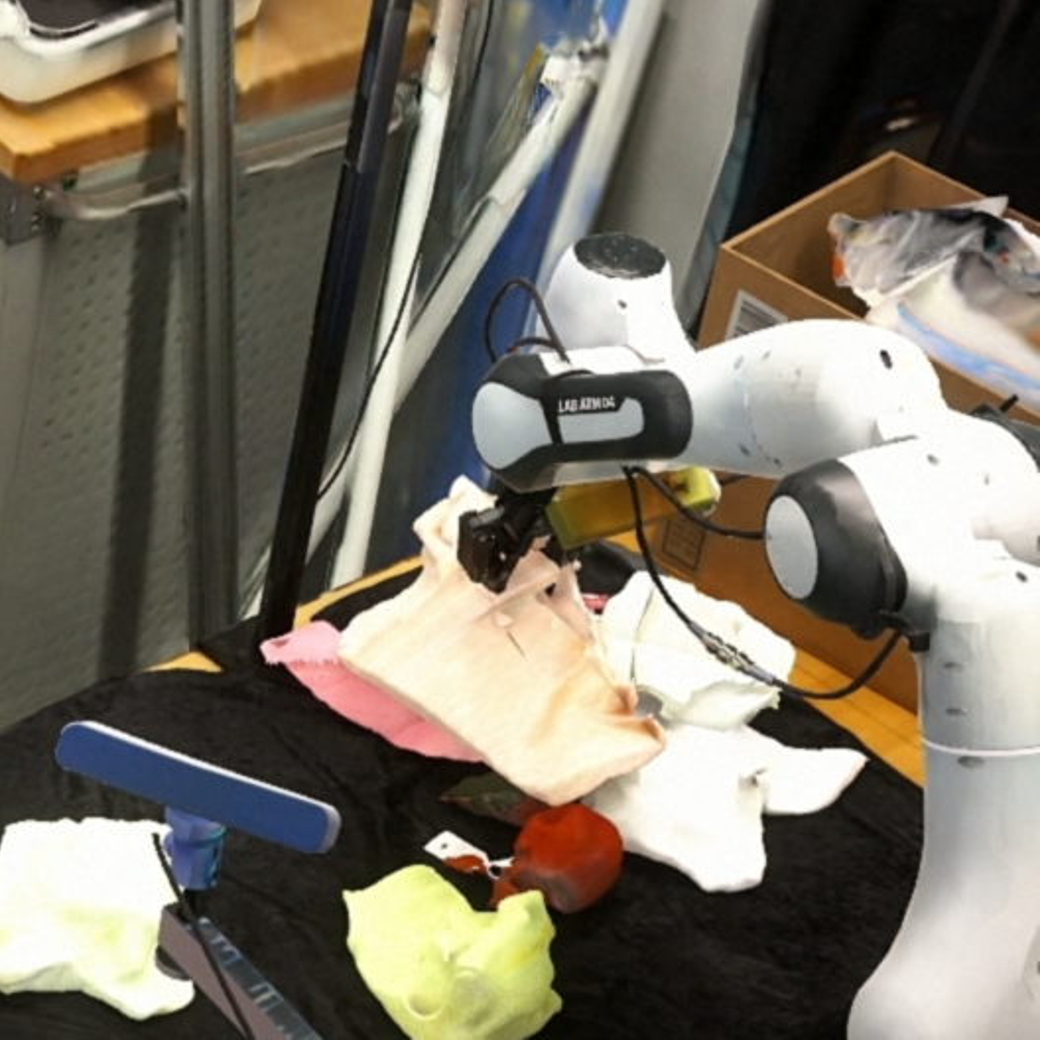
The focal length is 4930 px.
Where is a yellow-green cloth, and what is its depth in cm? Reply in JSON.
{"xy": [424, 985], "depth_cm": 360.1}
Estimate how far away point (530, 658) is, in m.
3.79
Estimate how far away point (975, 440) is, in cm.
322.7
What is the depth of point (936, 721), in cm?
316.2
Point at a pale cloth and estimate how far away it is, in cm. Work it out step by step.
Location: (438, 654)
Edge pixels: (462, 746), (576, 583)
Apparent size = √((576 − 462)² + (746 − 583)²) = 199 px
Physical size ≈ 16.1 cm
Distance from the camera = focal length × physical size ÷ apparent size = 4930 × 16.1 ÷ 199 = 398.9 cm
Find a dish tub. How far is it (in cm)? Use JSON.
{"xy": [50, 36], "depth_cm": 436.4}
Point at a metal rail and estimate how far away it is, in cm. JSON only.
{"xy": [209, 615], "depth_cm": 468.9}
